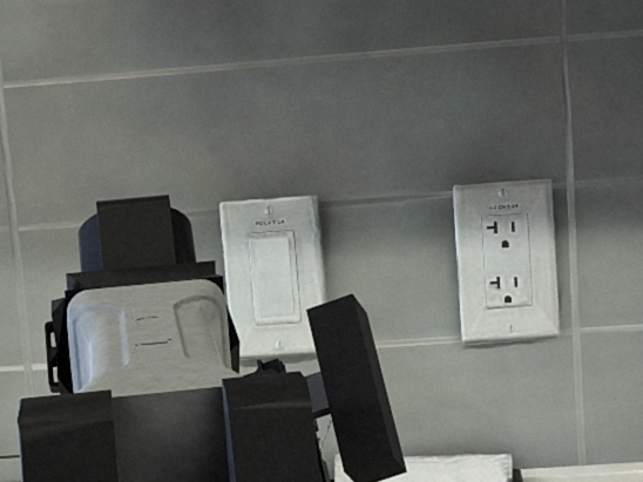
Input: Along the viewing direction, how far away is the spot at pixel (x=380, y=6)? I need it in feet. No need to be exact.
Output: 4
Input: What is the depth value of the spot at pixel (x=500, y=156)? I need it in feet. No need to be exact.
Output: 4
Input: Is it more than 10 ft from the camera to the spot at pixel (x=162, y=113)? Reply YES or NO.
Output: NO
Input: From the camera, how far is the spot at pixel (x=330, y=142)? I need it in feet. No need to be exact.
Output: 4
